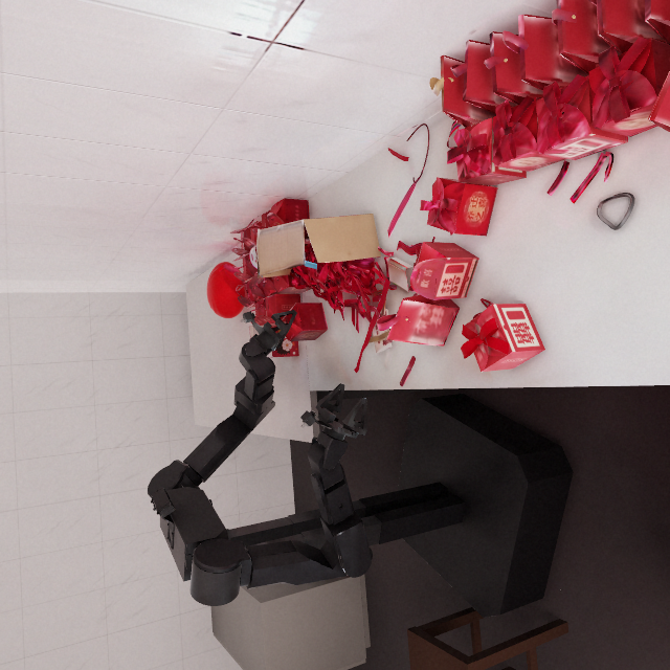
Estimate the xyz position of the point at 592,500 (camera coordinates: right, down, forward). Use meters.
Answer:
(0.821, 0.530, 1.833)

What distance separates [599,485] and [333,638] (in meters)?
1.746

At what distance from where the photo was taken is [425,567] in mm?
2595

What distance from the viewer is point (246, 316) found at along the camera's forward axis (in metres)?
1.721

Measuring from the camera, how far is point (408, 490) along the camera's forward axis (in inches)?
79.80

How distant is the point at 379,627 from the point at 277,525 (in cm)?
156.2

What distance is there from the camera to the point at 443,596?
2.494 m

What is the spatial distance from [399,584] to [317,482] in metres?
1.636

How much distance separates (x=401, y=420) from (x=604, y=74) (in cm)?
205.1

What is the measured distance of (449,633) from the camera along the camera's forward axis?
2.467 metres

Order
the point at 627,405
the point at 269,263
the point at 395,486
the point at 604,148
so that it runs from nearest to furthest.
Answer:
the point at 604,148, the point at 269,263, the point at 627,405, the point at 395,486

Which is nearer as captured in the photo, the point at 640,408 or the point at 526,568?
the point at 640,408

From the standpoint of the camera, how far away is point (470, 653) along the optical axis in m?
2.357

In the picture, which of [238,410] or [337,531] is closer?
[337,531]

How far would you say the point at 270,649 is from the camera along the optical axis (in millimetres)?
2743

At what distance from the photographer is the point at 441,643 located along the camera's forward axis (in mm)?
1849

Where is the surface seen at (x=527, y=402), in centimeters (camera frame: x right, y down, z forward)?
(68.5, 24.1, 204.7)
